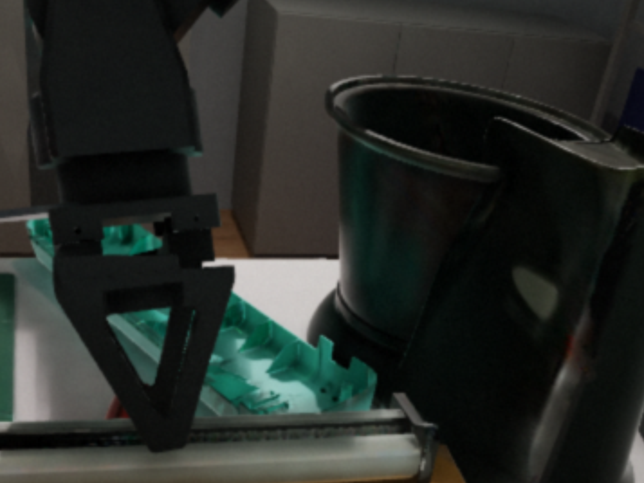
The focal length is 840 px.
camera proximity the black round container @ (399, 236) vs the long narrow bar @ (38, 456): the long narrow bar
camera distance point (4, 375) minus point (448, 474): 135 millimeters
point (368, 437) depth from viewpoint: 391 millimeters
point (468, 455) depth value: 493 millimeters
point (450, 332) observed depth: 519 millimeters
farther from camera (point (60, 157) vs point (552, 357)): point (552, 357)
